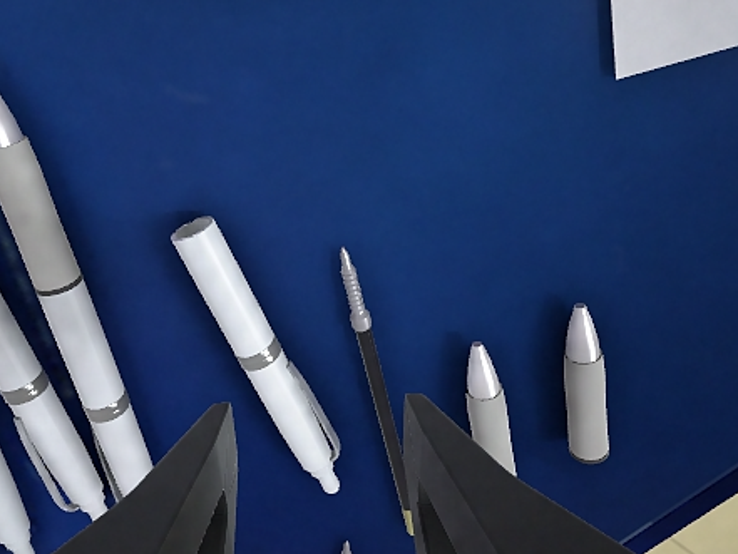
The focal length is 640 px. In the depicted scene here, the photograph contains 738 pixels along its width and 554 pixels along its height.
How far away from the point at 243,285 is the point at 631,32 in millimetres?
108

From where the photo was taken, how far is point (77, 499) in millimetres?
186

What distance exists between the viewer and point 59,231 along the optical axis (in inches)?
5.85

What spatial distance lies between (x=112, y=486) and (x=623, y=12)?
0.187 m

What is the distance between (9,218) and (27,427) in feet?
0.207

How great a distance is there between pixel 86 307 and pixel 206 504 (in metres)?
0.092

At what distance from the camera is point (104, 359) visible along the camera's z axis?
0.166 meters

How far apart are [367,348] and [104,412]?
0.074 m

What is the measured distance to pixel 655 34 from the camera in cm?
14.5

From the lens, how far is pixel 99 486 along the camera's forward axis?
190 mm

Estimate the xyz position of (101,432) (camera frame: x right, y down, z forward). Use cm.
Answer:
(-7.5, 4.3, 17.4)

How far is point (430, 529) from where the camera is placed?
0.325ft

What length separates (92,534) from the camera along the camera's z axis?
0.215 feet

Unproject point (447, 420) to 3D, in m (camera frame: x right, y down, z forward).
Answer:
(0.011, 0.021, 0.096)

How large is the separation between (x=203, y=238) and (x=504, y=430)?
0.338ft

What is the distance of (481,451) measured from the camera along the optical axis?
0.280 ft

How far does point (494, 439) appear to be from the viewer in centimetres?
18.8

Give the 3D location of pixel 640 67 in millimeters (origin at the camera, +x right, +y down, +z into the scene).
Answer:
(62, -48, 148)
